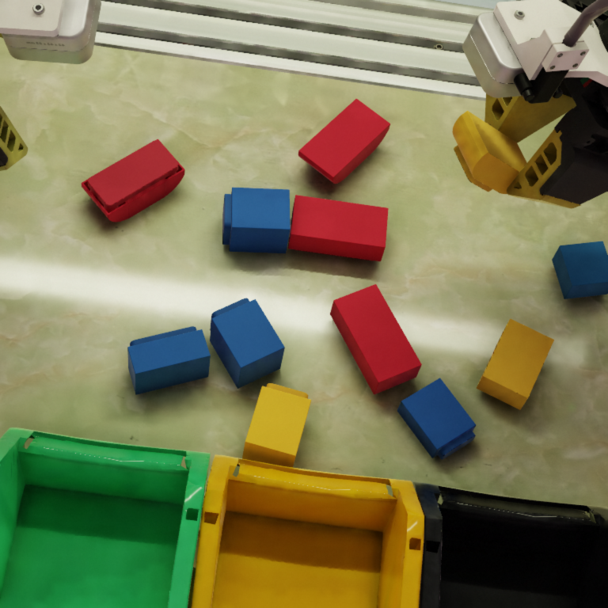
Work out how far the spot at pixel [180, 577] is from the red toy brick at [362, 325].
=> About 221 mm apart.
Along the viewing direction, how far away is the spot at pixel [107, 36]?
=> Roughly 923 mm.
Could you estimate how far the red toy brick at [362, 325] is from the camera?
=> Depth: 801 mm.
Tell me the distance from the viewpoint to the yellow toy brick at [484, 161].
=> Looks like 717 mm.
